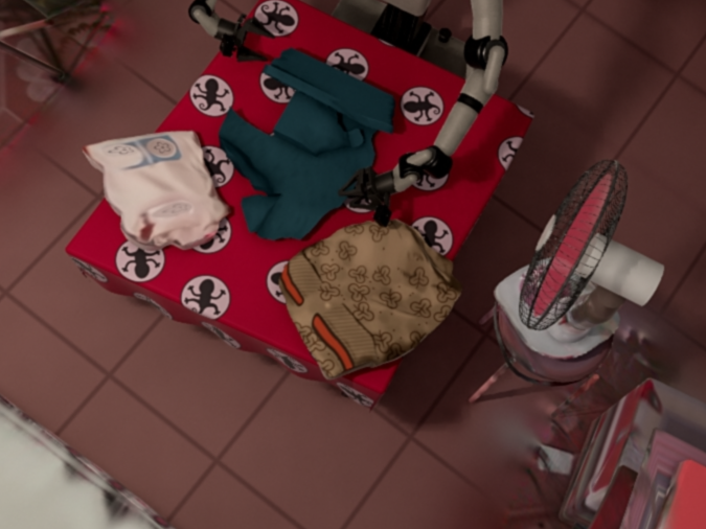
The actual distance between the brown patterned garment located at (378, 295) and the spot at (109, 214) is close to 69cm.
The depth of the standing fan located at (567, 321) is 241cm.
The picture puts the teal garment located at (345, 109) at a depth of 250cm.
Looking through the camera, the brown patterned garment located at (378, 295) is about 238cm away.
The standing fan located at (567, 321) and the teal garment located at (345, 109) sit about 77cm from each other.
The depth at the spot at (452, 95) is 264cm.
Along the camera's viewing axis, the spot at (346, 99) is 251cm out.
